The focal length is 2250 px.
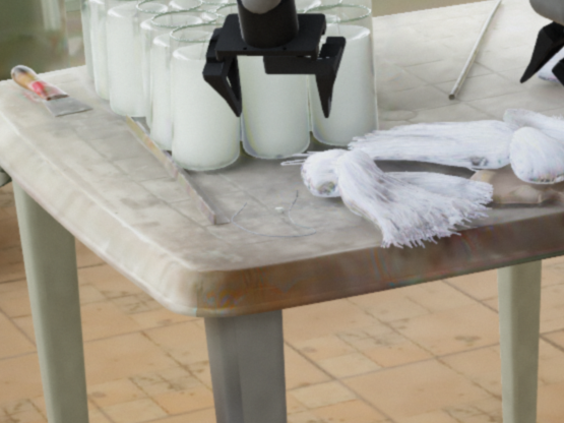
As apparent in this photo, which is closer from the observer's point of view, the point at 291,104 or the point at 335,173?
the point at 335,173

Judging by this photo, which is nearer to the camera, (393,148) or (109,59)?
(393,148)

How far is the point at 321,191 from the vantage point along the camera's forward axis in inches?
92.57

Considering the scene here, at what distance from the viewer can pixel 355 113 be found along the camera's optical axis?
253.1cm

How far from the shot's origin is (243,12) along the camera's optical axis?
2.194 meters

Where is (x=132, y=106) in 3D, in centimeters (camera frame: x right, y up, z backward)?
(-17.9, 12.6, -269.6)

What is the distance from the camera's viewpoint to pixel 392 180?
7.529 ft

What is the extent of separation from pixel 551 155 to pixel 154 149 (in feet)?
1.561

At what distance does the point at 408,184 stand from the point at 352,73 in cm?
25.7

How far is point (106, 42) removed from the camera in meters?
2.751

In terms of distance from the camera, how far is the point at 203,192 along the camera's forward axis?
241.5 centimetres

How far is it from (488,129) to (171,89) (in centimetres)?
35.7

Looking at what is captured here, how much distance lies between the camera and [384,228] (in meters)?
2.226

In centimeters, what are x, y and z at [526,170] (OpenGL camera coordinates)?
(25.4, 4.3, -233.1)

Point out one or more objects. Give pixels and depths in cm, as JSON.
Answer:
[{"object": "thin flat strip", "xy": [201, 201], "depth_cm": 235.8}]

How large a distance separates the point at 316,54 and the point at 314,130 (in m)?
0.365

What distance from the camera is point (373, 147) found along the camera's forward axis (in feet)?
8.104

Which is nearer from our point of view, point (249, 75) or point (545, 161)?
point (545, 161)
